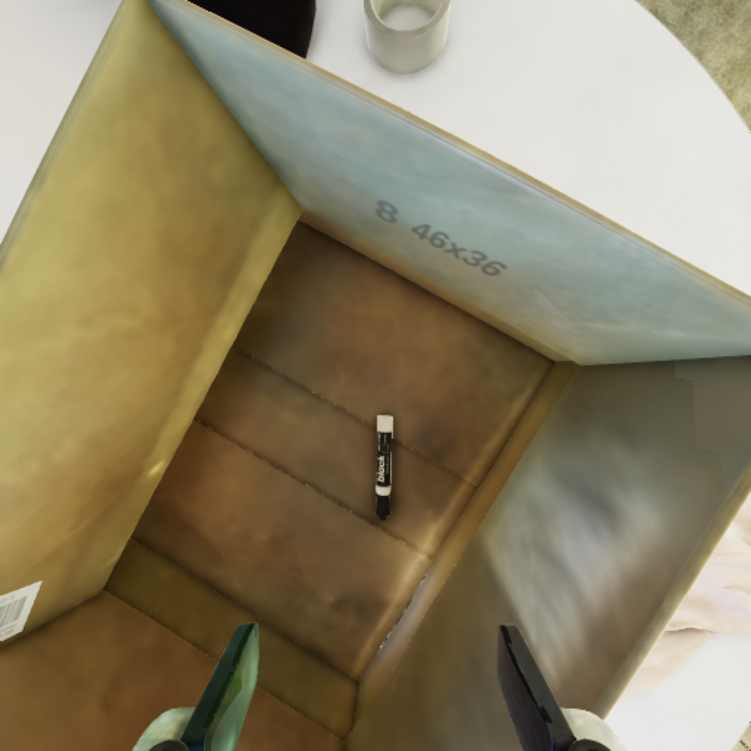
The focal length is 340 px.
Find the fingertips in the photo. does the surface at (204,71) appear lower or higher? higher
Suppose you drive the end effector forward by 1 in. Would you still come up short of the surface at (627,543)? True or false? true
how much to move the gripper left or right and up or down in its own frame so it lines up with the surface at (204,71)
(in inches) left by 4.0, then up by 10.6
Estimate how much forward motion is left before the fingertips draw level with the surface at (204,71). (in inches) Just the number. 3.4
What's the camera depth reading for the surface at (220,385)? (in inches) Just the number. 16.7
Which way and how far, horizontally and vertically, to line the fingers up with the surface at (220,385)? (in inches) left by 7.7, then up by 2.4
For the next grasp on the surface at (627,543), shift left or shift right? right
